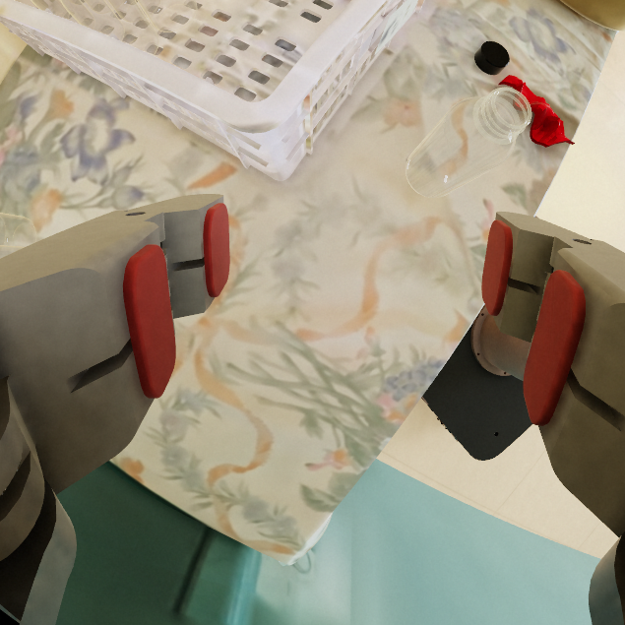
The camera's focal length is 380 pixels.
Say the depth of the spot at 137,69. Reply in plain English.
Roughly 0.175 metres from the viewpoint.
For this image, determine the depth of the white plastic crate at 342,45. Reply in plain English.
Roughly 0.174 metres.
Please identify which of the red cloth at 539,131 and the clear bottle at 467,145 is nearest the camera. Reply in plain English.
The clear bottle is closest.
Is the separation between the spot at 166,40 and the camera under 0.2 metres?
No.
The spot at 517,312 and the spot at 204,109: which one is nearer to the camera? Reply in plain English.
The spot at 517,312 is nearer.
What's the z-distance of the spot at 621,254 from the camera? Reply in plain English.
0.073 metres, roughly.
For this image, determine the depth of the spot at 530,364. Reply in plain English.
Maybe 0.077 metres.
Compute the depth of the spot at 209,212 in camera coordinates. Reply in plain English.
It's about 0.118 metres away.
